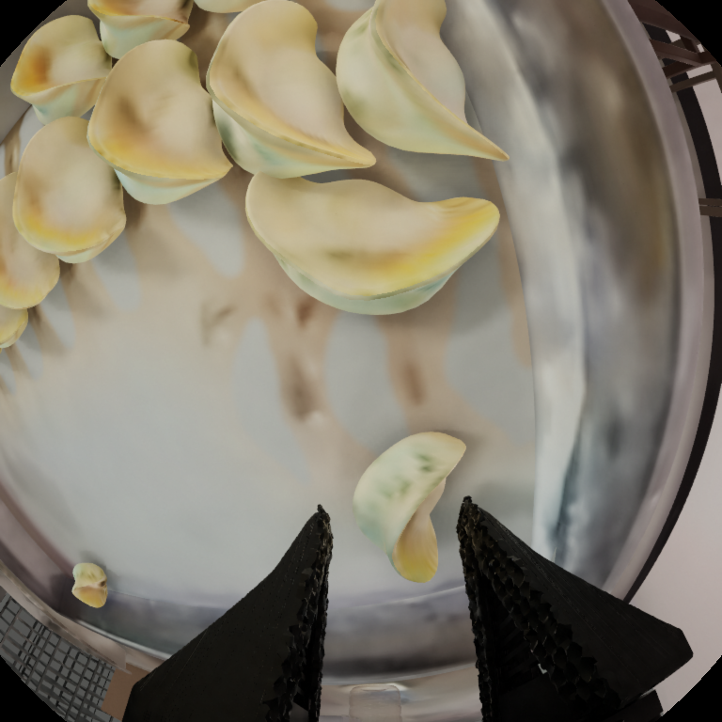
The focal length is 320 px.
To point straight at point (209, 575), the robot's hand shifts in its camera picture down.
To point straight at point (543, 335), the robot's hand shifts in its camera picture up.
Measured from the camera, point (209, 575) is 14 centimeters away.
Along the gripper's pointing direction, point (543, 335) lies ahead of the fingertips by 1 centimeter.
